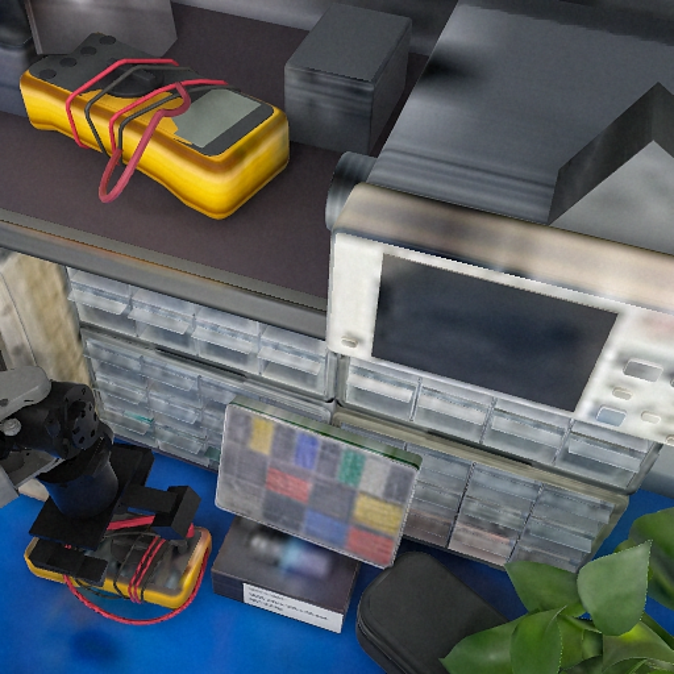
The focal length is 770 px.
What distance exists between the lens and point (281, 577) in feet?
2.519

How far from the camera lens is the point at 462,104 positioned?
43.6 centimetres

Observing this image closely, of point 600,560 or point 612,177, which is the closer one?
point 612,177

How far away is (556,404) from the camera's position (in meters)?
0.392

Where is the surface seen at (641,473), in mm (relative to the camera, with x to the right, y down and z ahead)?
(262, 117, 664)

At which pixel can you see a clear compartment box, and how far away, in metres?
(340,506), 0.755 metres

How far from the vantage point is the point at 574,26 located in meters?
0.507

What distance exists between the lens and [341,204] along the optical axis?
0.419 meters

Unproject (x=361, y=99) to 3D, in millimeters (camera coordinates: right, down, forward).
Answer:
(16, -160, 521)

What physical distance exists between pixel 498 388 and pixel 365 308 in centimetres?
8.1

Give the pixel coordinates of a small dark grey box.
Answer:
(327, 99)

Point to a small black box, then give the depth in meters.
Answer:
(256, 549), 0.787 meters

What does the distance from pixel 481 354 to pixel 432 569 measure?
44.5cm

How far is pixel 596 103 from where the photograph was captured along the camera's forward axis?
0.444 metres

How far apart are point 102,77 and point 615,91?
1.073 feet

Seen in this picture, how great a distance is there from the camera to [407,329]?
1.272ft

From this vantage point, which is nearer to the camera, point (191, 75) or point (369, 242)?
point (369, 242)

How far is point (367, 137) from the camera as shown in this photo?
542mm

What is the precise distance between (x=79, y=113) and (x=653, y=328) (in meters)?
0.383
